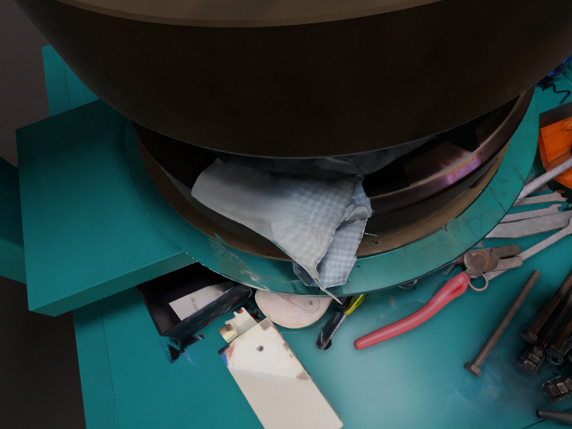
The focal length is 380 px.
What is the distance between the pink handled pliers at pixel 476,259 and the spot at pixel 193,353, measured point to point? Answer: 368 mm
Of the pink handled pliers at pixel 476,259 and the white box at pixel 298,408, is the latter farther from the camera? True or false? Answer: false
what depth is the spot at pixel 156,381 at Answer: 469 mm
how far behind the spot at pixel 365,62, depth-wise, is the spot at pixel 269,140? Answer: 46 mm
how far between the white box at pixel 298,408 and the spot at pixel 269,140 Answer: 302 mm
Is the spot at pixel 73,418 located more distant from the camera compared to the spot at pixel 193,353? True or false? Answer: true
